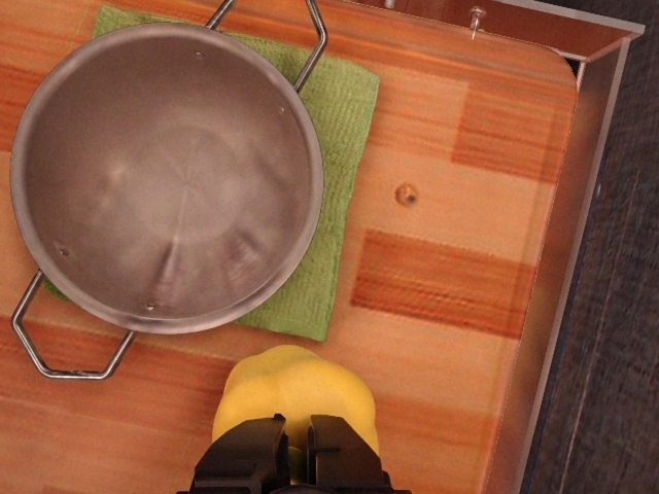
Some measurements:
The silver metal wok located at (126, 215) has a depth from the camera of 22.4 cm.
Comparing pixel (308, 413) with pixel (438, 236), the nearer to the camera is pixel (308, 413).
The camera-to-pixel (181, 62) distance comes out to 20.7 cm.
